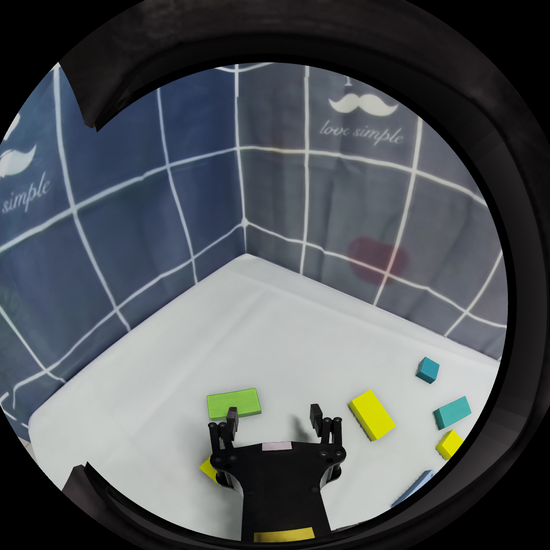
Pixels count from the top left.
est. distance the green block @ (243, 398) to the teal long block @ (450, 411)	28 cm
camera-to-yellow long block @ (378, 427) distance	17 cm
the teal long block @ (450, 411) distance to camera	16 cm
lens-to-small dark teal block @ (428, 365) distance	23 cm
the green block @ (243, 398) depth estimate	21 cm
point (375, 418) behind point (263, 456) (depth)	8 cm
